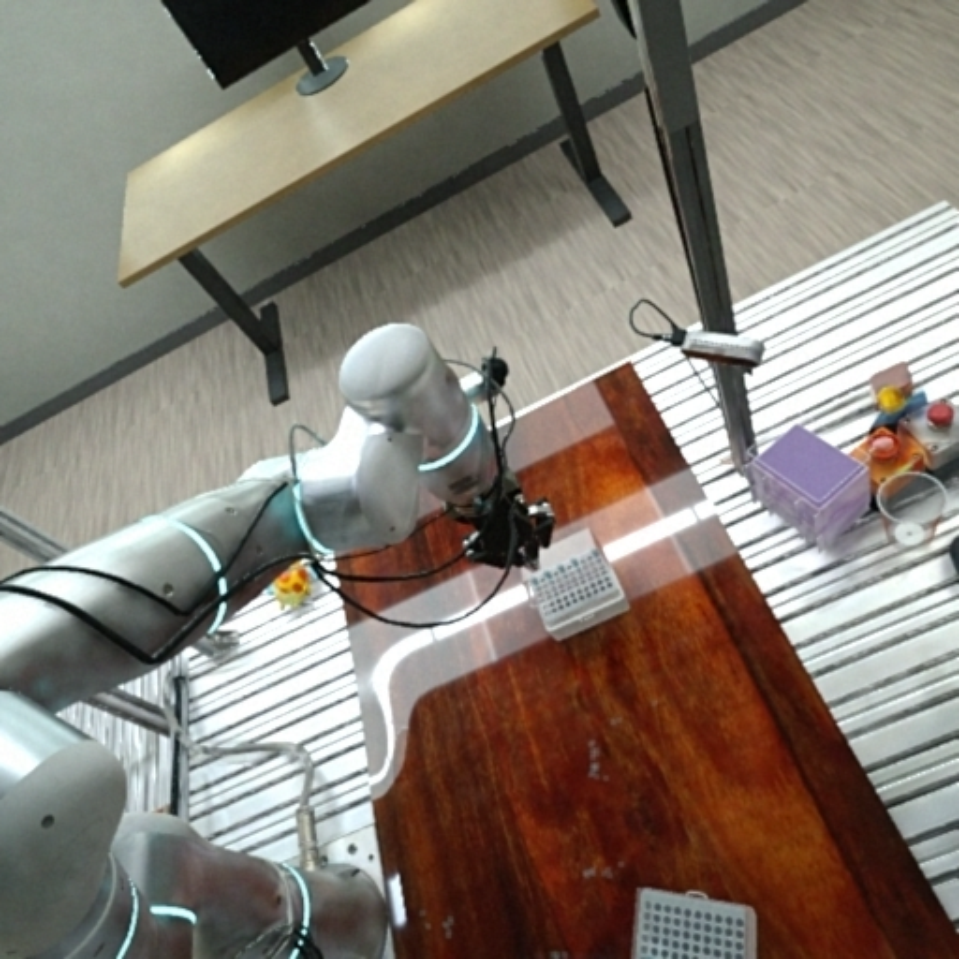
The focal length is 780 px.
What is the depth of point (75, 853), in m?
0.384
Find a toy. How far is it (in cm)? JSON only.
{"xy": [894, 411], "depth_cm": 102.8}
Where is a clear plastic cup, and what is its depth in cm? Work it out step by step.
Position in the image: (918, 514)
Endpoints: (912, 472), (912, 552)
Apparent span = 552 - 472 = 80 px
Actual span ~ 10.4 cm
Depth = focal length * actual span / apparent span = 780 * 10.4 / 80 = 101.4 cm
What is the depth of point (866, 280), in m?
1.250
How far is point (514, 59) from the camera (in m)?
2.162
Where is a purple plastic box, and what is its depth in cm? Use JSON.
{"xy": [815, 493], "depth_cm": 94.9}
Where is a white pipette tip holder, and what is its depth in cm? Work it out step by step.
Position in the image: (581, 570)
Endpoints: (530, 604), (612, 566)
Apparent span = sqrt((612 - 530)**2 + (604 - 566)**2) = 90 px
Actual span ~ 12.2 cm
Depth = focal length * actual span / apparent span = 780 * 12.2 / 90 = 105.7 cm
